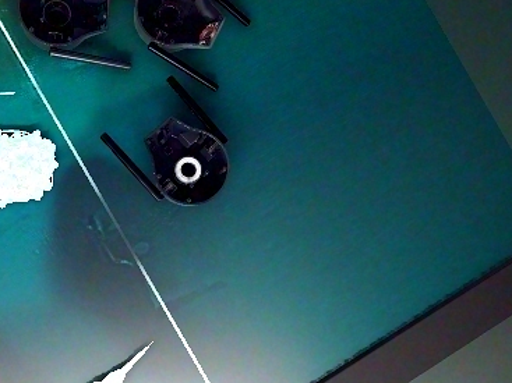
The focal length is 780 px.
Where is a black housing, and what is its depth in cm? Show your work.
Pixel: (216, 173)
Endpoints: (139, 182), (211, 120)
Apparent size = sqrt((211 - 139)^2 + (182 - 120)^2) = 95 px
Real size ≈ 14.9 cm
Depth = focal length * real size / apparent size = 780 * 14.9 / 95 = 122.3 cm
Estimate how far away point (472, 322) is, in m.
1.273
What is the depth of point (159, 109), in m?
1.253
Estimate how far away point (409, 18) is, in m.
1.321
